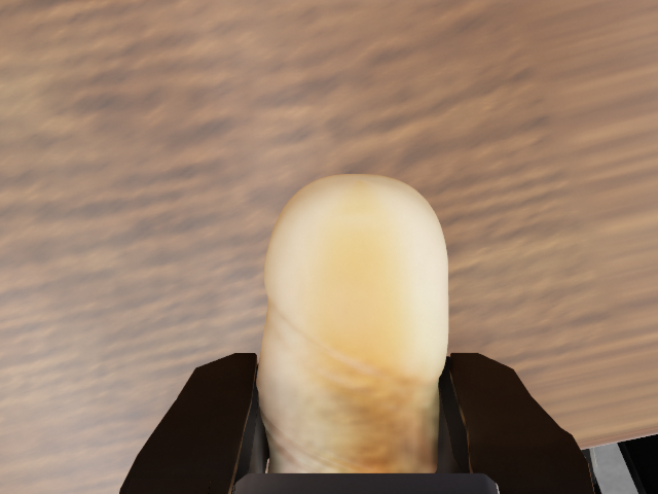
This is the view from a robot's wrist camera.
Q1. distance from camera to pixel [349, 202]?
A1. About 0.139 metres

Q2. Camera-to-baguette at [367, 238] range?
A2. About 0.139 metres

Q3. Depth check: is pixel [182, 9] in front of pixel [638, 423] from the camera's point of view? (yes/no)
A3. Yes

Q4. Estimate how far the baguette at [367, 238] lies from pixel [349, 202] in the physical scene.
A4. About 0.006 metres

